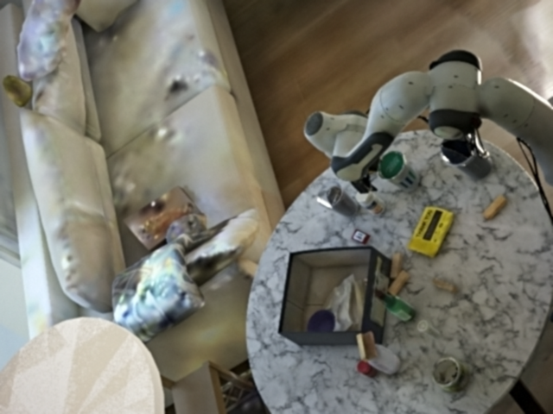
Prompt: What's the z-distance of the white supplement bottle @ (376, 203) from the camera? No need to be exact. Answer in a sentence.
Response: I'd say 359 cm.

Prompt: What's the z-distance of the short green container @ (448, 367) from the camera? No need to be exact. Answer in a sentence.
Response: I'd say 326 cm.

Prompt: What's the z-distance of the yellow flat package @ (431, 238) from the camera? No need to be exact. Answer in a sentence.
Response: I'd say 345 cm.

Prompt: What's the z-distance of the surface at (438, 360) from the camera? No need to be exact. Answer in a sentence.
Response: I'd say 322 cm.

